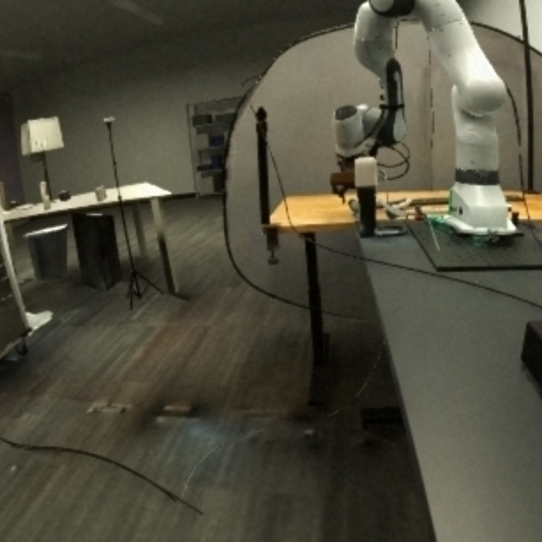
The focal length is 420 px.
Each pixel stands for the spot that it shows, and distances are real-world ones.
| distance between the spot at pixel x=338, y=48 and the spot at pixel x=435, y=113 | 2 ft. |
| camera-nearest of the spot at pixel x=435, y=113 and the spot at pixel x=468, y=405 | The spot at pixel x=468, y=405. |
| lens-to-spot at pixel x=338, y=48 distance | 6 ft. |
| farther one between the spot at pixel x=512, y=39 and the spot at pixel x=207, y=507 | The spot at pixel x=512, y=39. |
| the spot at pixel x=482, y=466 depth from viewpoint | 1 ft. |
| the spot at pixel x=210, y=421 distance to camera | 5 ft. |
